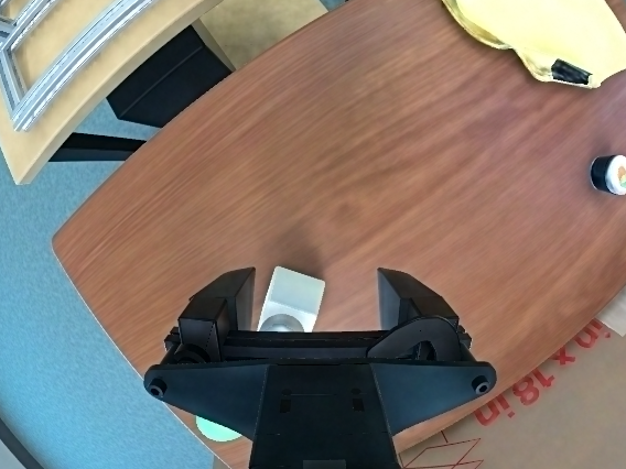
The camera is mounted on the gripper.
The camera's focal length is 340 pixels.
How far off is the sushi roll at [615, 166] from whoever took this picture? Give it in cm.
18.5 cm
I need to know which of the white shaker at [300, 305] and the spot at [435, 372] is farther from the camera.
The white shaker at [300, 305]
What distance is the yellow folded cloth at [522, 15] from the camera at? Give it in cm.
17.9 cm
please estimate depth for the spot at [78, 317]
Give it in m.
1.026 m
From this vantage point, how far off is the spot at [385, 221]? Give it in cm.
22.9 cm
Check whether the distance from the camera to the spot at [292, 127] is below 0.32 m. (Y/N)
Y
